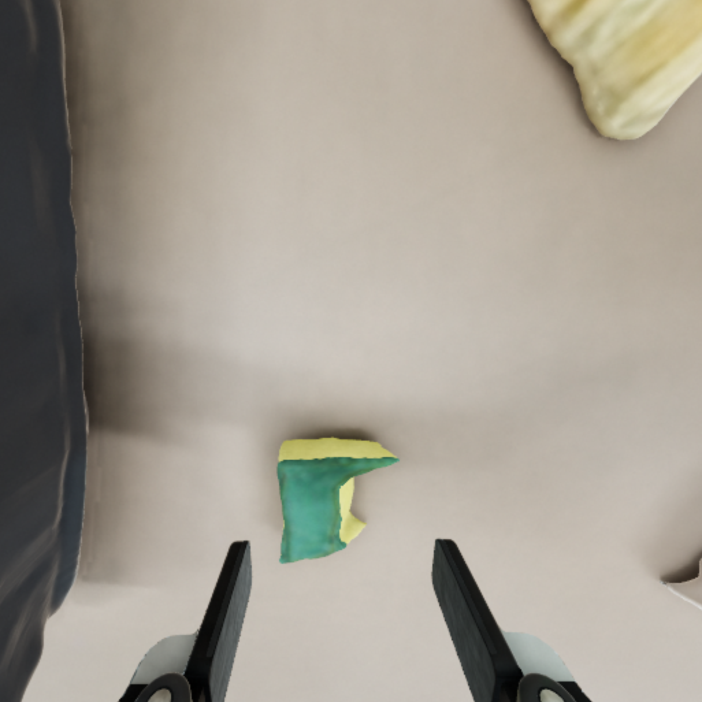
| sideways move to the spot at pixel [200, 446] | Left: 7.6 centimeters. |
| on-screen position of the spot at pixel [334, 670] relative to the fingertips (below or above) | Below. |
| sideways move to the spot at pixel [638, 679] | Right: 22.4 centimeters. |
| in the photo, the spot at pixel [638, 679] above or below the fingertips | Below. |
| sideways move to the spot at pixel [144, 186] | Left: 8.9 centimeters. |
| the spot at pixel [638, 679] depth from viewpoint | 20.8 centimeters. |
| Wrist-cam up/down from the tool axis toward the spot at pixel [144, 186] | Up. |
